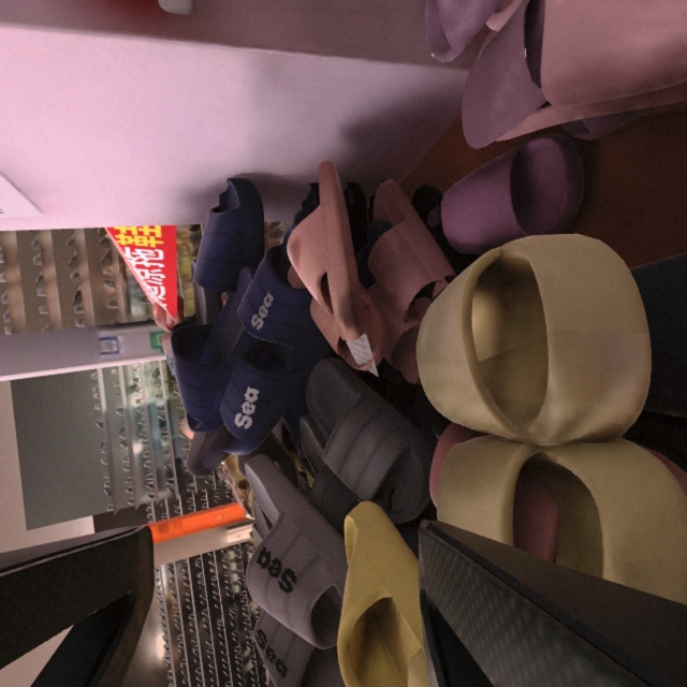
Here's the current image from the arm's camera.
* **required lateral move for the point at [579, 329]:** right
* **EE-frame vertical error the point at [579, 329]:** up 0.04 m
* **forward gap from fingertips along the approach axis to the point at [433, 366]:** 0.15 m
